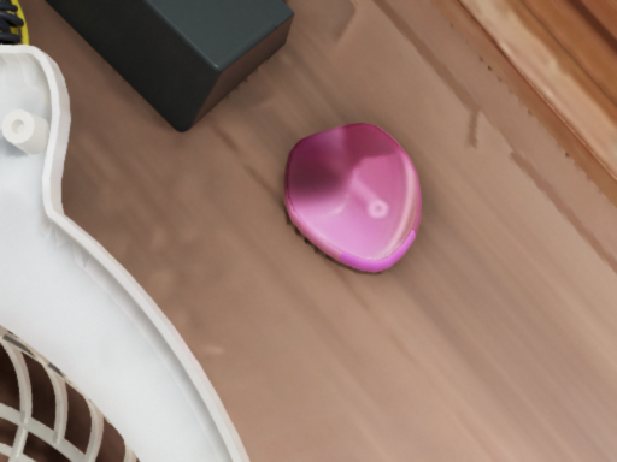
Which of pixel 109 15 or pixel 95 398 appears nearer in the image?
pixel 95 398

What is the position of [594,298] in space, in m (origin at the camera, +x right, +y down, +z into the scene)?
(0.082, 0.019, 0.487)

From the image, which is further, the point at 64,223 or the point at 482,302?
the point at 482,302

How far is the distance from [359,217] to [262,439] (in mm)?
68

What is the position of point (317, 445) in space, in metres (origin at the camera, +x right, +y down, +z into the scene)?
(0.003, 0.060, 0.478)

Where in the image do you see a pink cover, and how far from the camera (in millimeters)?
(333, 181), 481 millimeters

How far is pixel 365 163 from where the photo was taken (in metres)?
0.482

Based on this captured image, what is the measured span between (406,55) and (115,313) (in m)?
0.175

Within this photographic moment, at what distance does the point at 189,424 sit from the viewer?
0.354m

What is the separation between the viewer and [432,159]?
1.631 ft

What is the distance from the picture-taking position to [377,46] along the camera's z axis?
0.506 meters

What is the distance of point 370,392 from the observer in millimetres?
481

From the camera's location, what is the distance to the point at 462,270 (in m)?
0.489

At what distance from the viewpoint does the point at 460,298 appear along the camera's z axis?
487mm

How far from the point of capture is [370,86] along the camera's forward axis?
19.79 inches

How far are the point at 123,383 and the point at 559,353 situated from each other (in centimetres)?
16.5

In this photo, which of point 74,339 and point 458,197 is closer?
point 74,339
